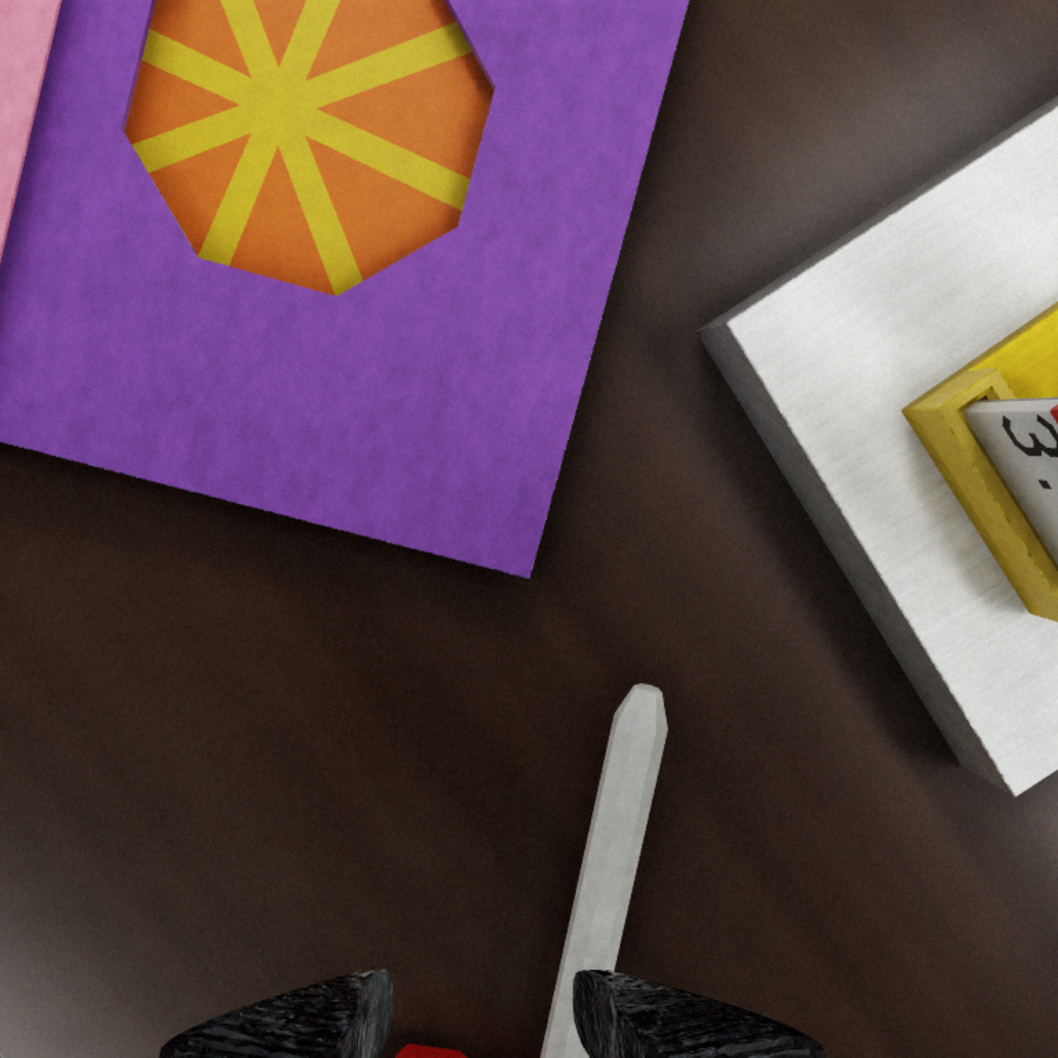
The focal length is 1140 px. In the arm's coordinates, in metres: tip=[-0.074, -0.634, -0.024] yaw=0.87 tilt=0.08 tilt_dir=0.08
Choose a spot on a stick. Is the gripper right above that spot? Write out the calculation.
Stick: pixel (633, 755)
Where the gripper would land: (464, 881)
Gap right in the picture: about 0.031 m
Gap up in the picture: about 0.034 m
Picture right, in the arm's axes = (cos(yaw), sin(yaw)) = (cos(0.87), sin(0.87)) = (0.645, 0.764)
Picture up, in the arm's axes = (-sin(yaw), cos(yaw)) = (-0.764, 0.645)
Move = gap right * picture right + gap up * picture up = 0.031 * (0.645, 0.764) + 0.034 * (-0.764, 0.645) = (-0.006, 0.046) m
Target = tip + move = (-0.074, -0.634) + (-0.006, 0.046) = (-0.080, -0.588) m
Distance to move = sqrt((-0.006)^2 + 0.046^2) = 0.046 m
Lined up (within 0.02 m)? 0.046 >= 0.02, so no
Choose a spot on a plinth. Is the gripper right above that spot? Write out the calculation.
Plinth: pixel (949, 237)
Where the gripper would land: (464, 881)
Gap right in the picture: about 0.090 m
Gap up in the picture: about 0.132 m
Picture right, in the arm's axes = (cos(yaw), sin(yaw)) = (cos(0.87), sin(0.87)) = (0.645, 0.764)
Picture up, in the arm's axes = (-sin(yaw), cos(yaw)) = (-0.764, 0.645)
Move = gap right * picture right + gap up * picture up = 0.090 * (0.645, 0.764) + 0.132 * (-0.764, 0.645) = (-0.043, 0.154) m
Target = tip + move = (-0.074, -0.634) + (-0.043, 0.154) = (-0.117, -0.480) m
Distance to move = sqrt((-0.043)^2 + 0.154^2) = 0.160 m
Lined up (within 0.02 m)? 0.160 >= 0.02, so no
